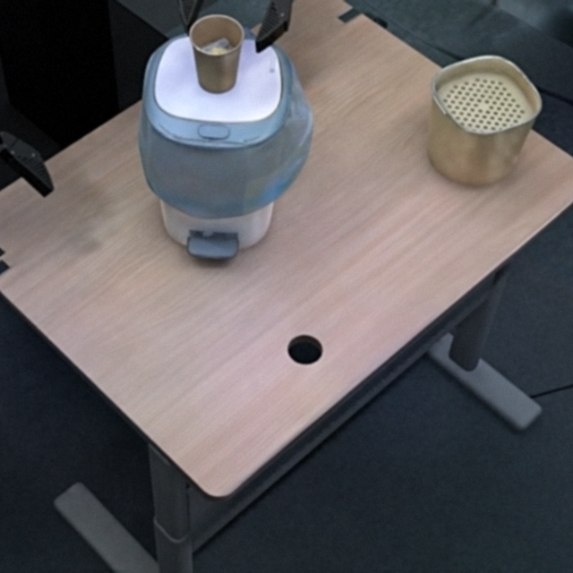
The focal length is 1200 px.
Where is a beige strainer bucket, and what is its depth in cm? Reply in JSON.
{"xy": [483, 163], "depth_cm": 175.3}
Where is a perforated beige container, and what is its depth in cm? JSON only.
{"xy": [488, 66], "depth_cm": 179.2}
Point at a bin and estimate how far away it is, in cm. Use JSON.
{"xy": [199, 180], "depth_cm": 157.1}
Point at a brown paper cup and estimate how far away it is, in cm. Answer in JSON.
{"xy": [218, 81], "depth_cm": 153.5}
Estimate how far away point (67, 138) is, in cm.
230.7
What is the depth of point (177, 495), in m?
1.646
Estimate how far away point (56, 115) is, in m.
2.254
